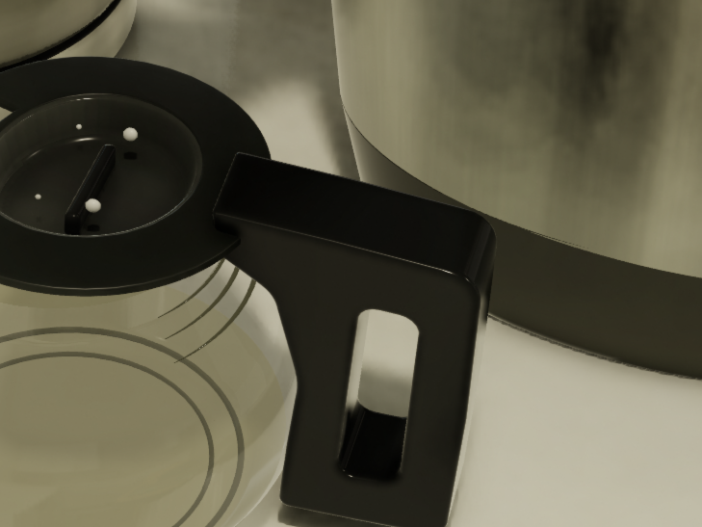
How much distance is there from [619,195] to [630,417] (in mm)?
69

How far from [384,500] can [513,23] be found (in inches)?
5.04

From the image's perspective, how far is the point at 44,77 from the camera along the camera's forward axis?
24.97 inches

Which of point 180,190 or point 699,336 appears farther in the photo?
point 699,336

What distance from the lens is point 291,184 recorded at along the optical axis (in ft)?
1.957

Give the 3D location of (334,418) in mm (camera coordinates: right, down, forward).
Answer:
(-4, 39, 619)

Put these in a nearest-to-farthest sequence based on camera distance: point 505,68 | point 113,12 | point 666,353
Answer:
point 505,68, point 666,353, point 113,12

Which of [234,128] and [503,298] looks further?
[503,298]

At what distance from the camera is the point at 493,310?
2.354ft

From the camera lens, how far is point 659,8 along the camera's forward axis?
62.1 cm

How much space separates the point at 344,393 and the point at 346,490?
3.3cm

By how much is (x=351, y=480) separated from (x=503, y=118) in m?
0.108

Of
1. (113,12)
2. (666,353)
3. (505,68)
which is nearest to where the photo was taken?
(505,68)

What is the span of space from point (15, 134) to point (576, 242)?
0.160m

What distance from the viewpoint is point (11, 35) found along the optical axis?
0.760m

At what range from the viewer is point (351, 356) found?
60.5cm

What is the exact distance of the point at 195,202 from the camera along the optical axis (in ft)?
1.955

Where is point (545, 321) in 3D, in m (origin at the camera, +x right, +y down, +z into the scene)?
(0.056, 0.017, 0.709)

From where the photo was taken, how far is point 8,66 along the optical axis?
769 millimetres

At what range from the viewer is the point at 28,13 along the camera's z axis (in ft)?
2.490

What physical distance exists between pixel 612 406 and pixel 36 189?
0.182 m

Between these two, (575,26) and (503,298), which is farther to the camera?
(503,298)

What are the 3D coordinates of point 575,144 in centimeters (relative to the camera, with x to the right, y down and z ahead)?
(6.0, -3.2, 65.8)
